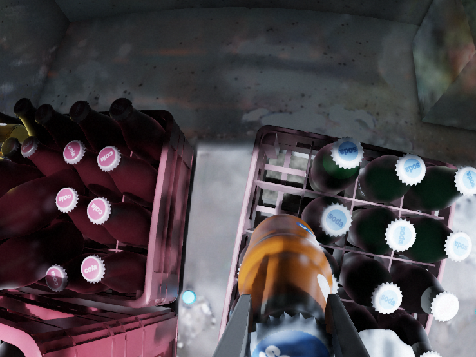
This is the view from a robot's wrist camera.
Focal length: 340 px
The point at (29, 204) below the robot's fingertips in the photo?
No.
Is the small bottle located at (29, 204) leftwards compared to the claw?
Yes.
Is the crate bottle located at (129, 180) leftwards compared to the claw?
Yes.
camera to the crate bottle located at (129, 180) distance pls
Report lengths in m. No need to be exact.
0.38
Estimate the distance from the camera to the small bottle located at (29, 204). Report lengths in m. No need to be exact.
0.28
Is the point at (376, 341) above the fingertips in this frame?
No.
